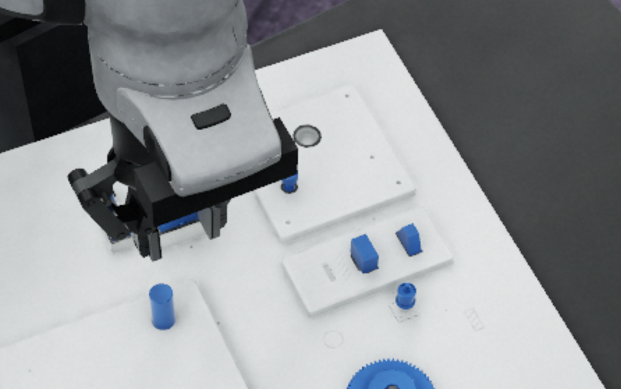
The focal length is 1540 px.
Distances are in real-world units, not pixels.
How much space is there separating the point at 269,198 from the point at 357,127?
0.095 metres

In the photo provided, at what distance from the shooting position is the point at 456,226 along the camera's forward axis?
3.762 feet

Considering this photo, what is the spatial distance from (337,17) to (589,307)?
12.95 inches

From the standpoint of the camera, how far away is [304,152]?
3.841 ft

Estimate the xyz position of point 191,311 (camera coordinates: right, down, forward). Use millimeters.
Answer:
(-83, 82, 1083)

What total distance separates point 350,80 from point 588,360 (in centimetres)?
29.9

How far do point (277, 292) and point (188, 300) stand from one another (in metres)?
0.066

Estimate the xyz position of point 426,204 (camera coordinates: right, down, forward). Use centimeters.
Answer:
(8.7, 0.7, 115.8)

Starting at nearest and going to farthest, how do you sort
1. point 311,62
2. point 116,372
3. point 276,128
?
1. point 276,128
2. point 116,372
3. point 311,62

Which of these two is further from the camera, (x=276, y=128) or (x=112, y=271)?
(x=112, y=271)

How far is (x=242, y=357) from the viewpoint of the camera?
107.9 centimetres

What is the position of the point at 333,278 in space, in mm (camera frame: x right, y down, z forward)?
(17, 60, 1109)

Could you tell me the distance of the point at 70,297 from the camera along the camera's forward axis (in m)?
1.103

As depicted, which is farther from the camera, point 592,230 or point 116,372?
point 592,230

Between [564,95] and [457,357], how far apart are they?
0.867ft

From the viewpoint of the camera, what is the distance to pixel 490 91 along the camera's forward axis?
1.231m

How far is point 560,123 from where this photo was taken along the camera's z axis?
121.4 centimetres

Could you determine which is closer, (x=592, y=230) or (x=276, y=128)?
(x=276, y=128)

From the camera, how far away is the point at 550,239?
115.1 centimetres

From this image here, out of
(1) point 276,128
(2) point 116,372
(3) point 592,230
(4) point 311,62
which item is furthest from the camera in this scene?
(4) point 311,62

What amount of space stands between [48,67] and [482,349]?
44.6 centimetres

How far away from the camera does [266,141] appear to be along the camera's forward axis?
0.858 meters

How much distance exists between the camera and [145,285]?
111.1 cm
